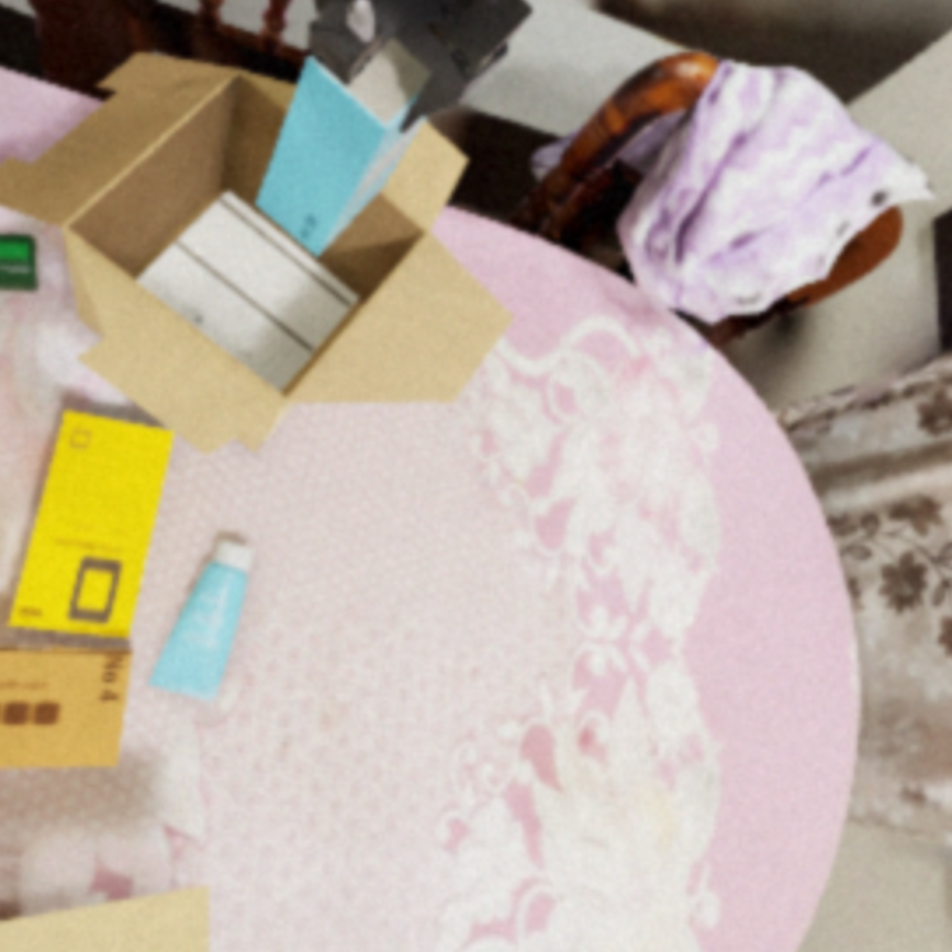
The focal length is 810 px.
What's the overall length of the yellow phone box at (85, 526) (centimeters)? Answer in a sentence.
Based on the photo, the length of the yellow phone box at (85, 526) is estimated at 16.9 centimetres.
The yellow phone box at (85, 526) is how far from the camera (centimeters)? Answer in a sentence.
The camera's distance to the yellow phone box at (85, 526) comes out to 64.4 centimetres.
